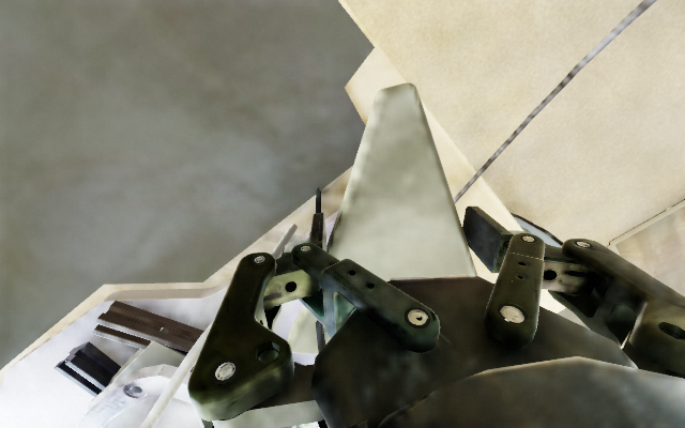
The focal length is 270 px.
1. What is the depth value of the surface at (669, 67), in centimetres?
87.6 cm
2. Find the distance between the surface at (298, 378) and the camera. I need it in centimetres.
7.1 cm
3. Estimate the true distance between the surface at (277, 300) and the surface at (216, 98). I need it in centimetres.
14.2 cm
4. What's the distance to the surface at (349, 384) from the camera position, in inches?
2.5 in
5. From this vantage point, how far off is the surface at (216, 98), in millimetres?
177 mm
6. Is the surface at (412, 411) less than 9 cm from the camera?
Yes
